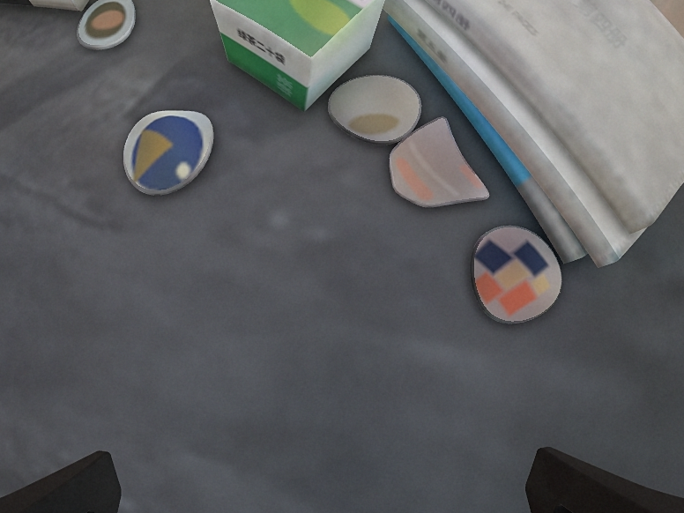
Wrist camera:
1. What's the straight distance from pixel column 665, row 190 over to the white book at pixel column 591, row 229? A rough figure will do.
about 6 cm
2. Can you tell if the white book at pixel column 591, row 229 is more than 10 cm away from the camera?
yes
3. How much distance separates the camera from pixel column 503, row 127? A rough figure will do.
about 28 cm
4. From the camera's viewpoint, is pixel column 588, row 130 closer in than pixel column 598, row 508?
no
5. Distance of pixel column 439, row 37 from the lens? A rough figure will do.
about 27 cm
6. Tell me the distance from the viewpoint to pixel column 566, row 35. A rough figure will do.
about 25 cm
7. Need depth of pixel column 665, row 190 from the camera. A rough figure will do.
about 24 cm
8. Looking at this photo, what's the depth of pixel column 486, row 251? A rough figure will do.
about 30 cm
